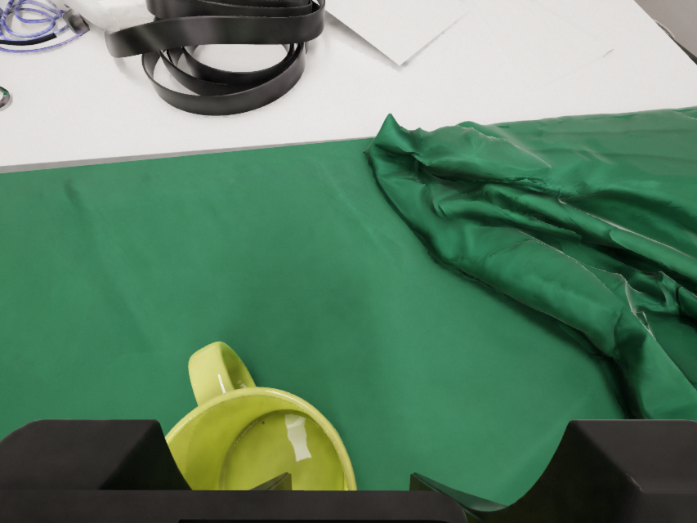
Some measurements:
Prompt: For the log: distance between the spot at [371, 1] and the black coiled band at [216, 22]? Give it in cm.
Response: 25.2 cm

Prompt: For the log: distance between the spot at [276, 20] and the spot at [482, 509]? Give it in cm.
Response: 44.3 cm

Prompt: For the log: distance between the spot at [44, 202] and the spot at [198, 31]? Give it in cm.
Response: 23.0 cm

Prompt: For the log: distance between the spot at [87, 306] and the spot at [691, 441]? Give it in cm.
Response: 32.7 cm

Prompt: How far is the black coiled band at [216, 22] from where the picture was taken? Give it in cm.
Response: 33.9 cm

Prompt: Can you tell how far the spot at [276, 20] is from the camera? Give it in cm.
Response: 35.9 cm

Prompt: At what distance from the camera does the spot at [44, 202] appear? Give it in cm.
Response: 29.8 cm

